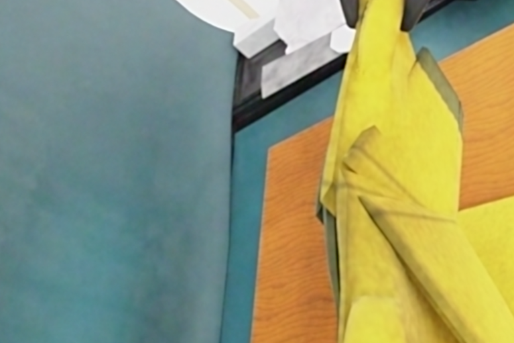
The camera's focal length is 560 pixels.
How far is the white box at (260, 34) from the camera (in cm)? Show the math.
True size ≈ 4.0 cm
Edges: (252, 19), (266, 46)
Apparent size = √((266 - 252)² + (46 - 19)²) = 30 px
Distance from the camera = focal length · true size / apparent size = 560 · 4.0 / 30 = 74.7 cm
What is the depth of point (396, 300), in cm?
12.6
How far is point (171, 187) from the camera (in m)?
0.632
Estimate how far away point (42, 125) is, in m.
0.533
